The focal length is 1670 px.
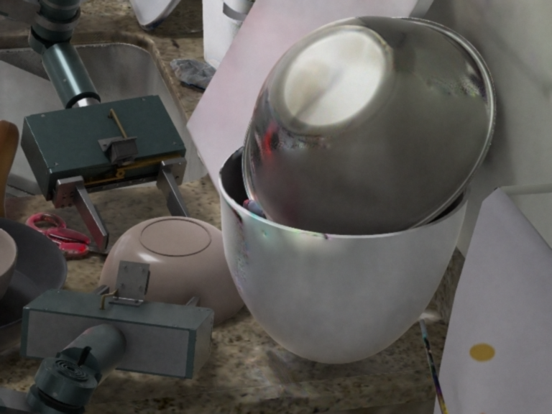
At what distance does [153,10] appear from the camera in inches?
87.65

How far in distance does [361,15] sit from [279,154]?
279mm

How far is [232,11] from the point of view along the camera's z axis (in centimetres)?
208.0

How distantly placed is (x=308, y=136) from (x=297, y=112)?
3.0 centimetres

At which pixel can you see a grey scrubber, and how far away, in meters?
[190, 68], 2.093 meters

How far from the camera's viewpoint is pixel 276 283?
1.450 metres

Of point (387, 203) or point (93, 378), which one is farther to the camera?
point (387, 203)

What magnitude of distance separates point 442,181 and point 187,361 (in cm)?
26.5

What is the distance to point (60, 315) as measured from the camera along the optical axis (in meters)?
1.415

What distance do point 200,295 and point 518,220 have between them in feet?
1.336

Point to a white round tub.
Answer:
(300, 280)

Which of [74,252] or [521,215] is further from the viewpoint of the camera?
[74,252]

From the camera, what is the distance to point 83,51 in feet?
7.345

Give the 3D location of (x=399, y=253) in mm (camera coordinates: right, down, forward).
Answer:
(105, 39, 1422)

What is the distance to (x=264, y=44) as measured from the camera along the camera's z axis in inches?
72.93

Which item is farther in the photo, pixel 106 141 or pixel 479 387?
pixel 106 141

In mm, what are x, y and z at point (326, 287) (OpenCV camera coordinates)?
(43, 69, 1433)

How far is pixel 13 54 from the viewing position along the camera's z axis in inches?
87.21

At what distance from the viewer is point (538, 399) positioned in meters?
1.205
